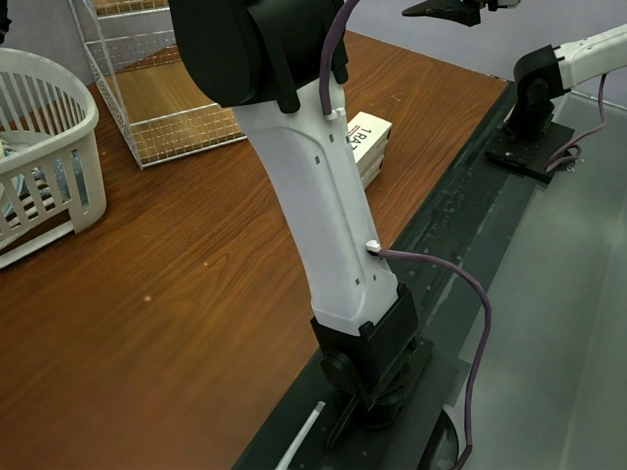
From the viewpoint of this photo, point <290, 120> is 0.274 meters away.
From the lens, the white laundry basket near <11, 60> is about 0.662 meters away.
The camera sees the white wire shelf near <92, 10> at a depth of 0.557 meters.
Point <417, 128> is at a depth of 0.874 meters.
In this image, the depth of point <142, 404> is roughly 0.484 meters.
From the viewpoint of this photo, point <123, 440> is 0.458 meters away.
